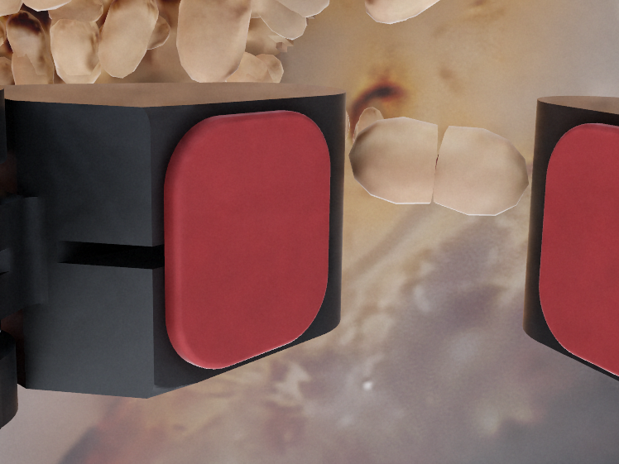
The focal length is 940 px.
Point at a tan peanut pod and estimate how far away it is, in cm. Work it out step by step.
Location: (485, 183)
Edge pixels: (436, 166), (527, 178)
Span in pixels = √((527 - 436)² + (178 - 166)²) = 92 px
Physical span ≈ 1.5 cm
Depth = focal length × physical span / span in pixels = 940 × 1.5 / 92 = 15.3 cm
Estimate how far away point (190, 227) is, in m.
0.119
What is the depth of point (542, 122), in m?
0.145
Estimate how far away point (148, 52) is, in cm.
26.4
